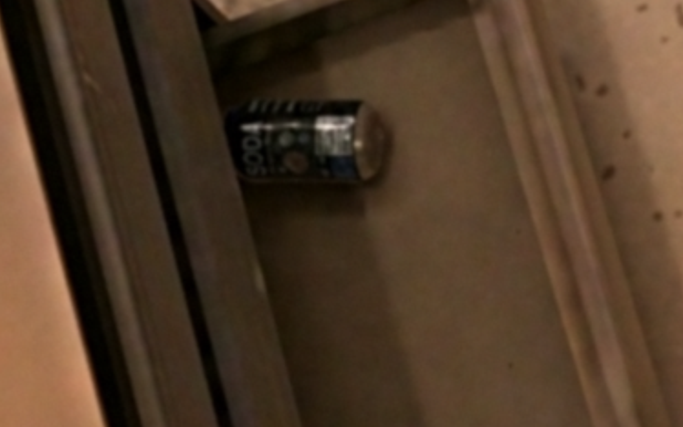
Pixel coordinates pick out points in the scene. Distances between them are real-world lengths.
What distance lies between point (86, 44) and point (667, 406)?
716 mm

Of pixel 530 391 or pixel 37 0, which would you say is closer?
pixel 37 0

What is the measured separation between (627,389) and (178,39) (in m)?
0.435

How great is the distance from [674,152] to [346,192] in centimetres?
27.8

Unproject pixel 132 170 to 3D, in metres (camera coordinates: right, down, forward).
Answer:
(-0.147, -0.030, 3.349)

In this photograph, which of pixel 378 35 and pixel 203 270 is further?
pixel 378 35

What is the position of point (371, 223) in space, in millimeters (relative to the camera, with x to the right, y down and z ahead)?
(24, 8, 3821)

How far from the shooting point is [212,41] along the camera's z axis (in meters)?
3.839

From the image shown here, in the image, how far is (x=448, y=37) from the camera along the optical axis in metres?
3.846

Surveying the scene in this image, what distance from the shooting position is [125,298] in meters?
3.240

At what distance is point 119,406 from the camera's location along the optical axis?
10.834 feet

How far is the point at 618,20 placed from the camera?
394.5 centimetres

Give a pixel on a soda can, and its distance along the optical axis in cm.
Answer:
[273,145], 379.6 cm

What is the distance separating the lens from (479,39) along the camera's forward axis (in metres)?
3.761

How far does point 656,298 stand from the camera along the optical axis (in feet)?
12.693

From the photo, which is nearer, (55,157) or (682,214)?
(55,157)

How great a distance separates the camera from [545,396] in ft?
12.263

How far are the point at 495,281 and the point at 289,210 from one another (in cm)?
18.7
